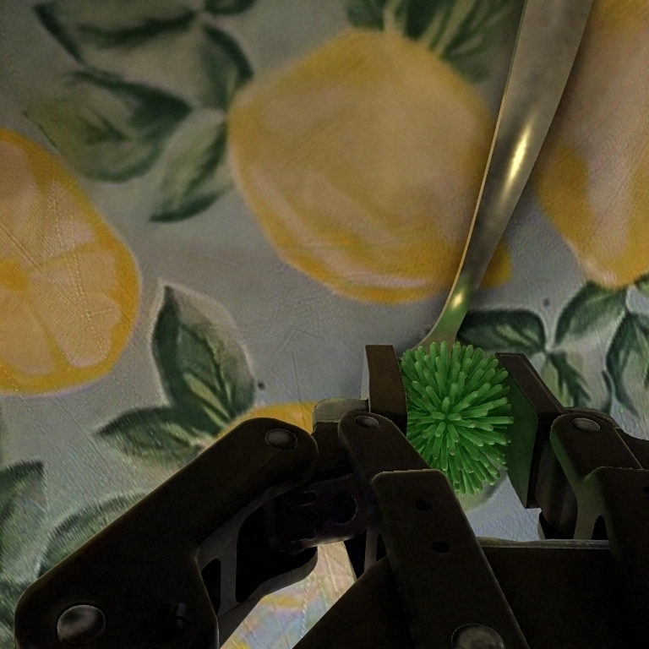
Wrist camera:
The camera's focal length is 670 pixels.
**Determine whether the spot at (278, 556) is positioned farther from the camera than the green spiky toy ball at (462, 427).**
no

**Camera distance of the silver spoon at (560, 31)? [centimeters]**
15 cm

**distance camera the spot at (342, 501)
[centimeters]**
12 cm

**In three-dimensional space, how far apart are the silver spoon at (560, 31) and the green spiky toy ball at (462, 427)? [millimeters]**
95 mm

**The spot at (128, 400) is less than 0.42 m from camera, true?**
yes

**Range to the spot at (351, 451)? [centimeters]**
12 cm

